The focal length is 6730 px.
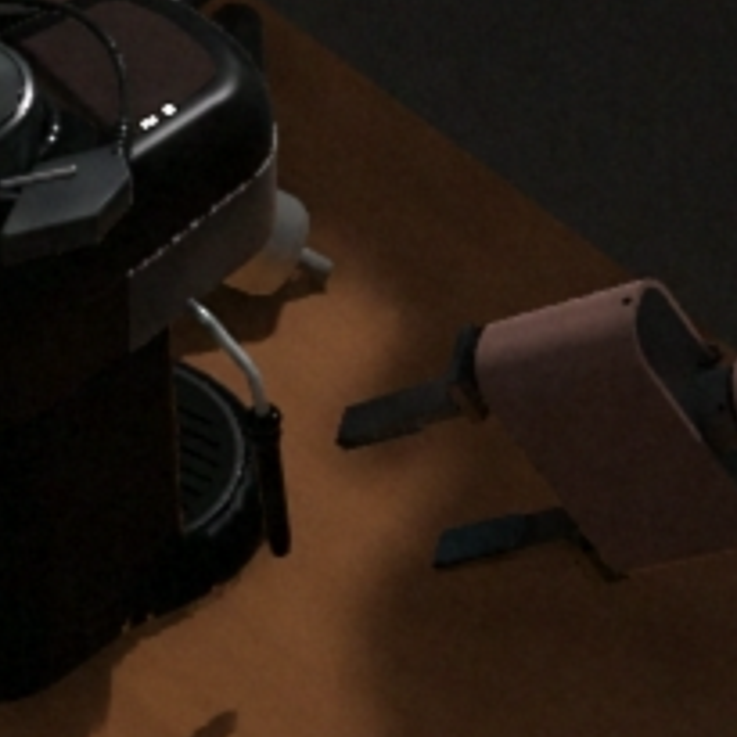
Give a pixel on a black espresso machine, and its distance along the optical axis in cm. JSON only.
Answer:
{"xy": [34, 461], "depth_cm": 298.7}

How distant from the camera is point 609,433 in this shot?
2947mm

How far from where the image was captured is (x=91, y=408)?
299.7 centimetres

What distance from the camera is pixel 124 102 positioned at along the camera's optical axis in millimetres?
2935

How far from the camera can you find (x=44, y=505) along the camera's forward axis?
301.1 centimetres

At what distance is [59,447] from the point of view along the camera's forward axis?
3.00 m

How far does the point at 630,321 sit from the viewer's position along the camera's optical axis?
9.545ft

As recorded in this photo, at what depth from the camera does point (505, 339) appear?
2.95 metres

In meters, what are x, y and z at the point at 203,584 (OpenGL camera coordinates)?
(-0.077, -0.100, -3.127)

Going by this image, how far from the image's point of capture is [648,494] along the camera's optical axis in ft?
9.75

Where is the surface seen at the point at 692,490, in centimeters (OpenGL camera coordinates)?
(14.2, -5.4, -296.3)
